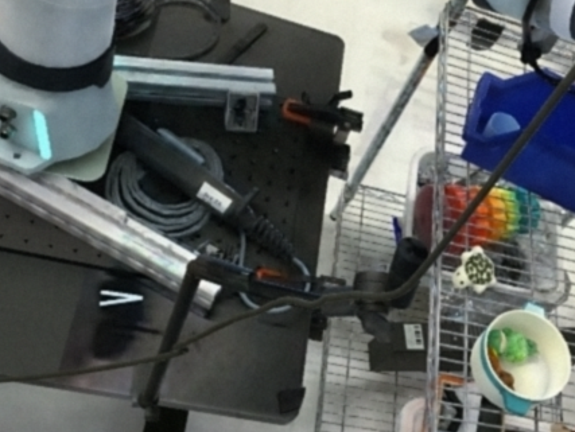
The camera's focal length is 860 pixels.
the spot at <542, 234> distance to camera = 1.86 m
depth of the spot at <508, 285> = 1.74 m
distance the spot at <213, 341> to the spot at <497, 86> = 0.60 m
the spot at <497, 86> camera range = 1.30 m
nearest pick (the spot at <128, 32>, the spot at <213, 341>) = the spot at <213, 341>
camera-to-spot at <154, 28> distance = 1.22 m
